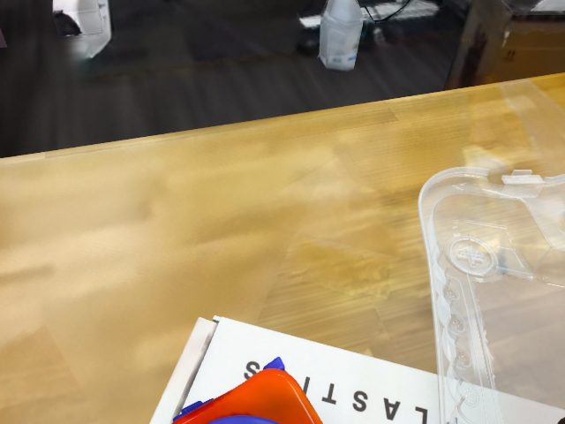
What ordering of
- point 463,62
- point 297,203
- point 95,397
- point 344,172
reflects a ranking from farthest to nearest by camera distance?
1. point 463,62
2. point 344,172
3. point 297,203
4. point 95,397

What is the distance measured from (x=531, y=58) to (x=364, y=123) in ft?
3.869

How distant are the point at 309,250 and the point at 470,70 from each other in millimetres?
1422

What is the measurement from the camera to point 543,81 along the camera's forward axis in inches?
25.29

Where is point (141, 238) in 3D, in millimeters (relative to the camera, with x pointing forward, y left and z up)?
(442, 124, -23)

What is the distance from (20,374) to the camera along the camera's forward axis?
0.355 meters

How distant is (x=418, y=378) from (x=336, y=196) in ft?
0.837

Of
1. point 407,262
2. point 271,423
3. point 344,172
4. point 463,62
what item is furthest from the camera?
point 463,62

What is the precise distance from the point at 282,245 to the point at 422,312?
0.428 feet

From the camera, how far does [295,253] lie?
43.9 cm

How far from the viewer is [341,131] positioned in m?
0.556

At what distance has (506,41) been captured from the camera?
141.5cm

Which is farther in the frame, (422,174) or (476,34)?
(476,34)

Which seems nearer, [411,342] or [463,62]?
[411,342]

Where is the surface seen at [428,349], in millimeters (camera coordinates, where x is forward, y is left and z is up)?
(384, -111, -105)

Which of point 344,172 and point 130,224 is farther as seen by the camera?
point 344,172

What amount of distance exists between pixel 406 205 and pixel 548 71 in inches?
52.67

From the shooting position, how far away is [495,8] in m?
1.471

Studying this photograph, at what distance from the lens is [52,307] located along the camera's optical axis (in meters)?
0.392

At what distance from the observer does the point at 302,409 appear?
143 mm

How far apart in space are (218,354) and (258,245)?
0.193 m

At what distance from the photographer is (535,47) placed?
1.460 metres

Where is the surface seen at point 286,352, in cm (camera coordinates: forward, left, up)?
(25.9, -0.2, -7.2)
